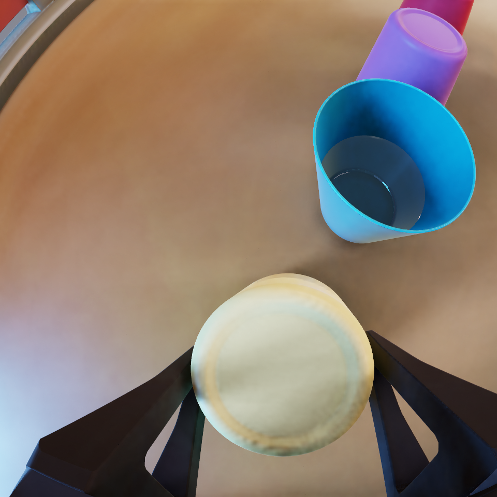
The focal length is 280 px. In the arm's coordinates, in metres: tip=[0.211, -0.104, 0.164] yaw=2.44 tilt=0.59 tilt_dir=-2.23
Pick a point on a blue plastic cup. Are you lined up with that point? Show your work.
Blue plastic cup: pixel (377, 158)
Spot straight below the gripper: (286, 329)
Offset right in the picture ~ 0.059 m
Offset up in the picture ~ 0.098 m
Picture right, in the arm's axes = (cos(yaw), sin(yaw)) = (cos(2.44), sin(2.44)) = (-0.764, 0.645)
Picture up, in the arm's axes = (-sin(yaw), cos(yaw)) = (-0.645, -0.764)
Move = offset right * picture right + offset up * picture up = 0.059 * (-0.764, 0.645) + 0.098 * (-0.645, -0.764) = (-0.108, -0.037) m
Target = tip + move = (0.211, -0.104) + (-0.108, -0.037) = (0.103, -0.141) m
Distance to move = sqrt((-0.108)**2 + (-0.037)**2) = 0.114 m
Lined up (within 0.02 m)? 0.114 >= 0.02, so no
